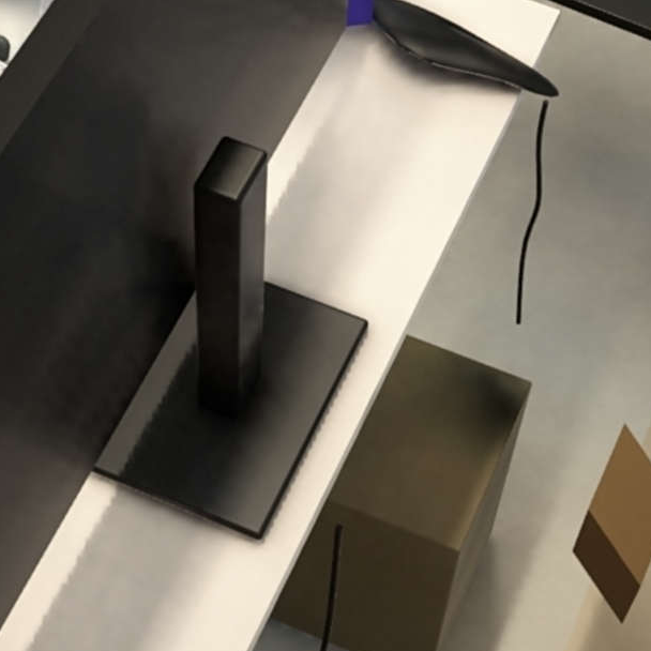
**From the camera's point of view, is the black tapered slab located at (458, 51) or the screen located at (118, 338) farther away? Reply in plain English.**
Given the screen located at (118, 338) and the black tapered slab located at (458, 51), the farther one from the lens is the black tapered slab.

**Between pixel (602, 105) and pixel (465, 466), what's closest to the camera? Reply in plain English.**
Depth-wise, of pixel (602, 105) and pixel (465, 466), the nearer is pixel (465, 466).

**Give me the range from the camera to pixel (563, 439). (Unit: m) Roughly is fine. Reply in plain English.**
Looking through the camera, pixel (563, 439) is about 2.4 meters away.

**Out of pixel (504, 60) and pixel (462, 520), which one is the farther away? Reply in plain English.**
Comparing how far pixel (504, 60) and pixel (462, 520) are from the camera, the farther is pixel (462, 520).

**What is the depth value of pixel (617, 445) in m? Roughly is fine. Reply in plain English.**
The z-distance from the camera to pixel (617, 445) is 1.9 meters.

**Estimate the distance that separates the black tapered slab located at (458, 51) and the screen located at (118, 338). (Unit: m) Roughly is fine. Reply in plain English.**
The straight-line distance between the black tapered slab located at (458, 51) and the screen located at (118, 338) is 0.6 meters.

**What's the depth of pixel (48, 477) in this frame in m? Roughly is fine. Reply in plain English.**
From where the picture was taken, pixel (48, 477) is about 1.2 meters away.

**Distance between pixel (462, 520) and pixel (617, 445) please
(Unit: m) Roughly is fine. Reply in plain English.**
Taking depth into account, pixel (462, 520) and pixel (617, 445) are 0.2 meters apart.

